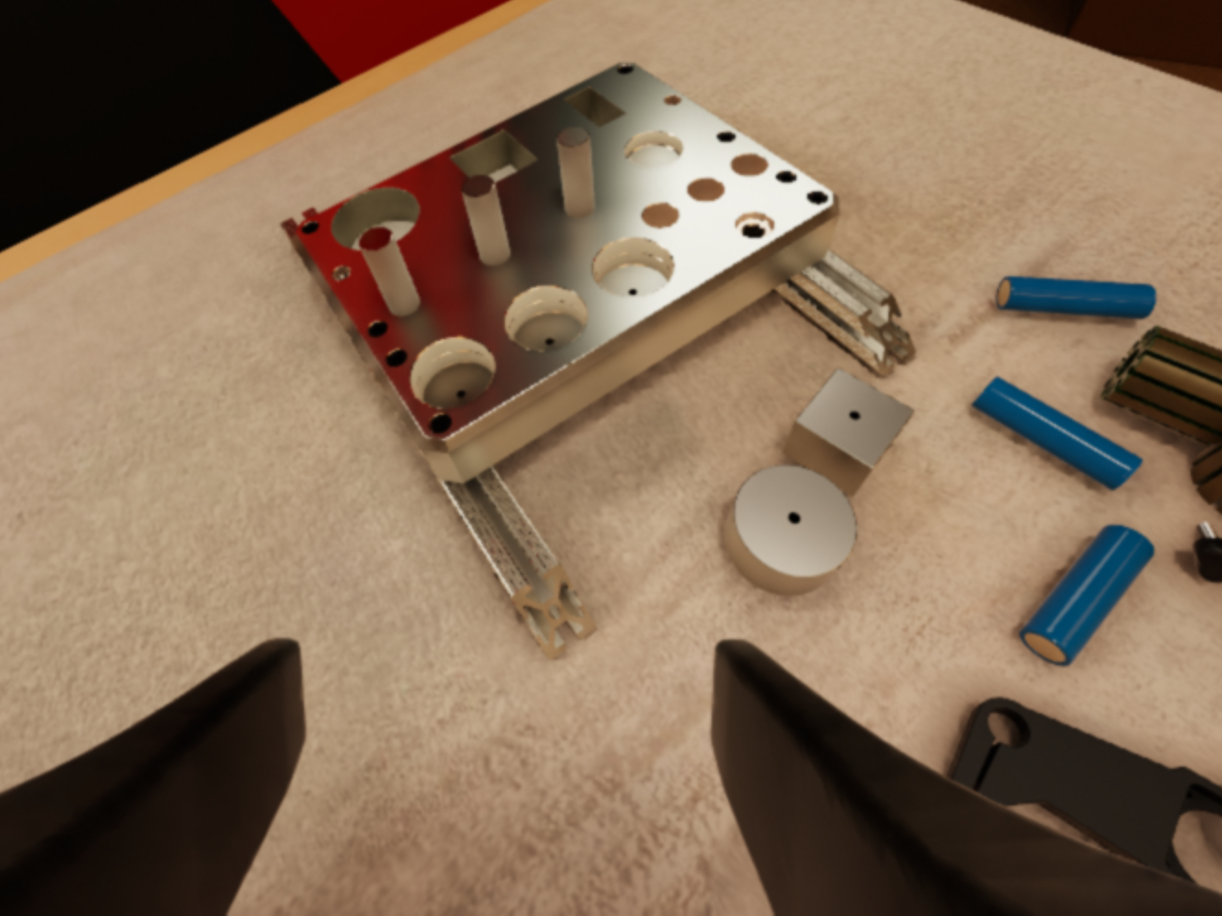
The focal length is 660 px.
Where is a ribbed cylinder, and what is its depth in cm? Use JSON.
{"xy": [1193, 375], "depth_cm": 28.6}
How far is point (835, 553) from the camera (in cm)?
27.0
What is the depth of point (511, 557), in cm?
29.1
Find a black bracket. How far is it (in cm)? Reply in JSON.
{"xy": [1075, 780], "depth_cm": 23.1}
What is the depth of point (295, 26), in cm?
86.7
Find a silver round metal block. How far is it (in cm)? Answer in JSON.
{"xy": [817, 537], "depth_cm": 27.4}
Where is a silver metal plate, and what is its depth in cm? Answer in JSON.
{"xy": [581, 301], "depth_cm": 31.9}
